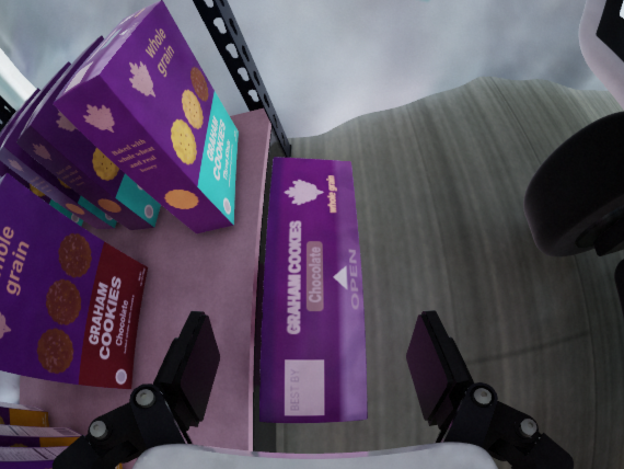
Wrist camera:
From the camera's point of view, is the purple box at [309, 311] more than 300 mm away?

No.

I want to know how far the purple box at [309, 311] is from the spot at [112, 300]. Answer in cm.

22.0 cm.

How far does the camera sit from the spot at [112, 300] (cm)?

22.7 cm.

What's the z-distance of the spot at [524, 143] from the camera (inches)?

13.5 in.

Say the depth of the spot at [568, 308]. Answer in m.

0.241 m.

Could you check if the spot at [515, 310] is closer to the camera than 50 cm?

Yes.

